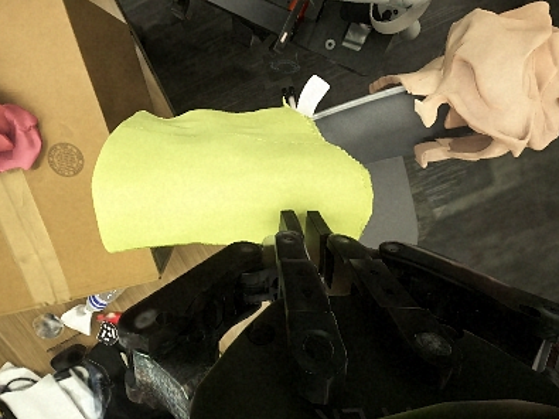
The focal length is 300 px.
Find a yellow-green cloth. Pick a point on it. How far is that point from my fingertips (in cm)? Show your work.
Where the fingertips would meet: at (296, 226), depth ≈ 17.0 cm
Yellow-green cloth: at (133, 196), depth ≈ 15.5 cm
Forward = object depth - fingertip depth = 15.5 - 17.0 = -1.5 cm
Right of the fingertips ≈ -8.8 cm
Down from the fingertips ≈ -1.8 cm
Total distance = √(forward² + right² + down²) = √((-1.5)² + (-8.8)² + (-1.8)²) = 9.1 cm
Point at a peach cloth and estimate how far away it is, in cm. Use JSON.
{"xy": [488, 94], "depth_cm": 29.7}
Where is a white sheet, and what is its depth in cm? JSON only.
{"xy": [54, 415], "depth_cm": 84.5}
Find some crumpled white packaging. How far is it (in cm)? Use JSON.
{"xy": [75, 380], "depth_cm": 82.5}
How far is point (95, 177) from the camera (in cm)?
15.9
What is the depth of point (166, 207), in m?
0.157
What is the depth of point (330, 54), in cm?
58.6
